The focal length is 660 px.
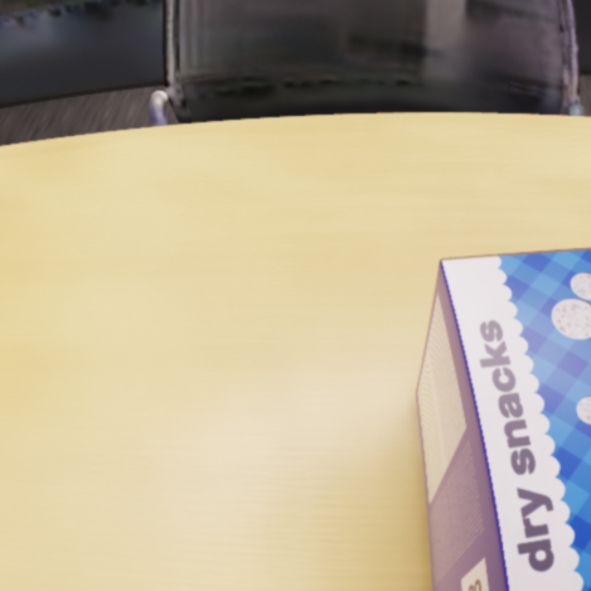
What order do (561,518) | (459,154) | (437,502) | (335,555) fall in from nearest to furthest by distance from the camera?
(561,518)
(437,502)
(335,555)
(459,154)

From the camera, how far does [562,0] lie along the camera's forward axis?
681 mm

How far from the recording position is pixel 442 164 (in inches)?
26.49

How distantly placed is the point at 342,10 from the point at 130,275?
42.9 centimetres

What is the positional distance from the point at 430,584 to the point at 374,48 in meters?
0.624

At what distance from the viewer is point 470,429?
335 mm

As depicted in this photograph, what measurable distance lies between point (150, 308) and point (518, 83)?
1.705ft

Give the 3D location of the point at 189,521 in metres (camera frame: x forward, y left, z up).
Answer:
(0.462, 0.076, -0.167)

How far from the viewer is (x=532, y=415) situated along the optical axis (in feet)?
1.044

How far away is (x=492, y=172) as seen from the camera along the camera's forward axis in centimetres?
66.2

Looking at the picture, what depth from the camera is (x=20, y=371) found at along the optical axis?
1.813 ft

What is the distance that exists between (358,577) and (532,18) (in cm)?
64.0

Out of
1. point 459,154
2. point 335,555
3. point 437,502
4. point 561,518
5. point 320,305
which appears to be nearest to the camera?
point 561,518

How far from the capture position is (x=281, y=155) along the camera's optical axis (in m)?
0.697

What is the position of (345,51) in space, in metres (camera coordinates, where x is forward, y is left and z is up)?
(0.796, -0.070, 0.308)

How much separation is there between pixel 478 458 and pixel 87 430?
1.076ft

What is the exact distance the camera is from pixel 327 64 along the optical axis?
2.671 ft

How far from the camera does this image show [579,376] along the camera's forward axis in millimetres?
329

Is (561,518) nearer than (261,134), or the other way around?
(561,518)

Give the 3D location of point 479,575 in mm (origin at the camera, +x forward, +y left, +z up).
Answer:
(310, -99, -140)

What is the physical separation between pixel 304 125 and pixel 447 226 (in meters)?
0.210

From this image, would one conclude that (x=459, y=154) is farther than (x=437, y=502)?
Yes

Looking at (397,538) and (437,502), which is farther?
(397,538)
